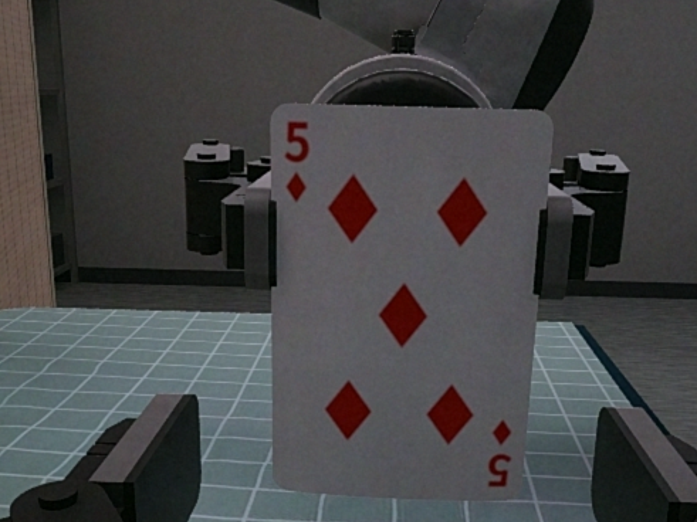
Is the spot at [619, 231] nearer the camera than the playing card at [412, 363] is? nope
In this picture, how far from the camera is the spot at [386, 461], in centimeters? 17 centimeters
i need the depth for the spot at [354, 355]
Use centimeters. 17 centimeters
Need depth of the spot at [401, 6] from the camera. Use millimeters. 372 millimeters
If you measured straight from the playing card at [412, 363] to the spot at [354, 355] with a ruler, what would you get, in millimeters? 12 millimeters
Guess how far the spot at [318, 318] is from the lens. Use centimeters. 17 centimeters
